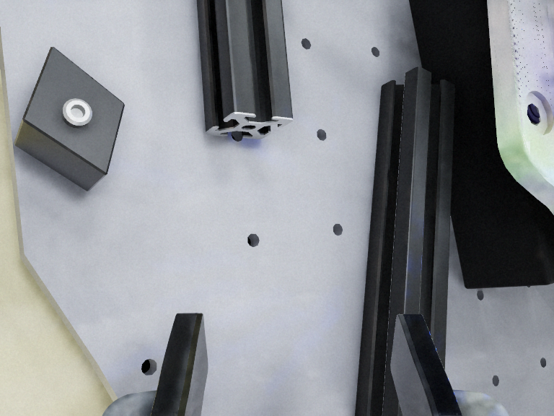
how far apart the black block at (81, 130) and the slotted rail at (253, 93)
Answer in mm. Leave out the unit.
62

Depth estimate for the black block at (81, 130), please. Answer in mm. Leave out the unit.
149

what is distance of the slotted rail at (253, 93) to the camera
Answer in mm. Leave out the unit.
184

How far away from the viewer does pixel (48, 63) sit? Answer in mm. Leave out the unit.
148

What's the camera depth reading for pixel (526, 275)? Answer in mm. Leave out the unit.
230

Compared with pixel (22, 155), is pixel (440, 149) closer to the camera?
No.

